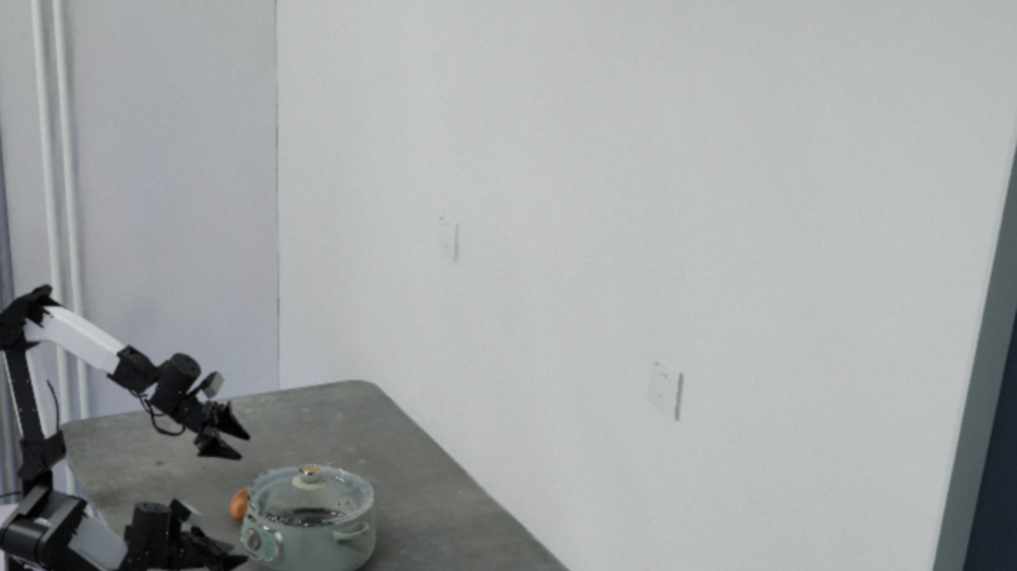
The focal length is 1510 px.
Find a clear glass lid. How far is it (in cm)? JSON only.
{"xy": [339, 494], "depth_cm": 284.8}
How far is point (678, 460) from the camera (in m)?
2.566
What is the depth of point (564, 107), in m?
2.724
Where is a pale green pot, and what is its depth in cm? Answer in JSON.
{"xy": [343, 540], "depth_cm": 281.3}
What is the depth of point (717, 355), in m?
2.419
